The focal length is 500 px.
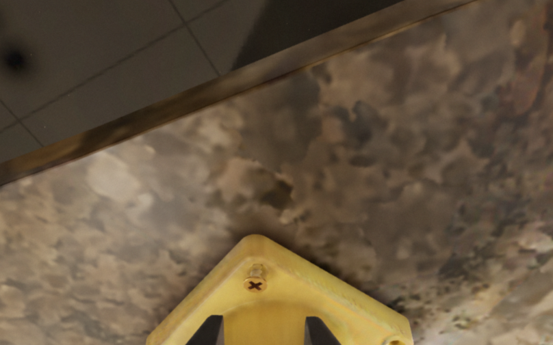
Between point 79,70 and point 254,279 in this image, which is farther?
point 79,70

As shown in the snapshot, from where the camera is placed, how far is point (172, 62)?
1053mm

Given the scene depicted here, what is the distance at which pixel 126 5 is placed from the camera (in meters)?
0.983

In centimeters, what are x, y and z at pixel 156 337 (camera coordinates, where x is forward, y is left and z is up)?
(15.5, 3.7, -5.1)

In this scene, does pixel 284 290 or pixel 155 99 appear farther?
pixel 155 99

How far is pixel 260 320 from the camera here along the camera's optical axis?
0.137m

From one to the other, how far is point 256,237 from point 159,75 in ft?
3.253

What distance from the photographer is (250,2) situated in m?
0.985

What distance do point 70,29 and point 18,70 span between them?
0.159m

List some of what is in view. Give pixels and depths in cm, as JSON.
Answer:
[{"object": "screw", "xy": [250, 283], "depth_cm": 13.0}]

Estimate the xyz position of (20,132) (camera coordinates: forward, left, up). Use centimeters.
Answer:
(114.3, 59.4, 9.4)

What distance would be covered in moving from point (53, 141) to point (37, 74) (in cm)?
17.1

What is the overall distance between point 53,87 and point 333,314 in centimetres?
109.0

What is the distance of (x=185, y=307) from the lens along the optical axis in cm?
14.8

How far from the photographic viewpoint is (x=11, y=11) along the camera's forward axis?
986mm

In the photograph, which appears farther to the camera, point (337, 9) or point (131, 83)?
point (131, 83)

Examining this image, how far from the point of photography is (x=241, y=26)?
3.323ft

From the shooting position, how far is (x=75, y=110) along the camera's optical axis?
1.113 metres
